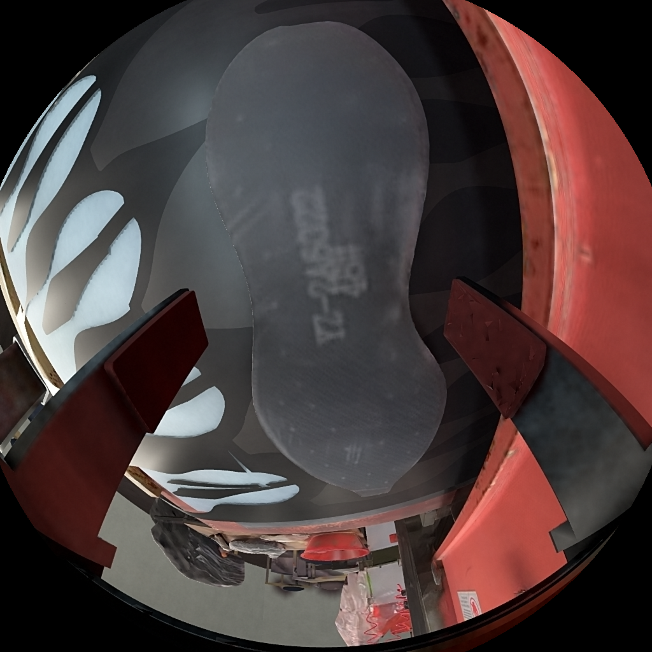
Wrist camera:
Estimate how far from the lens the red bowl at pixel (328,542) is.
Approx. 94.7 cm.
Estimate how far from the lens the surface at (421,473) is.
Approx. 22.7 cm.
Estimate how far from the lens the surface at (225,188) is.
Approx. 8.5 cm.
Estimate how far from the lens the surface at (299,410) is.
Approx. 13.9 cm.
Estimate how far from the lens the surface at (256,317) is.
Approx. 11.1 cm.
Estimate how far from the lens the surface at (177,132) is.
Approx. 8.4 cm.
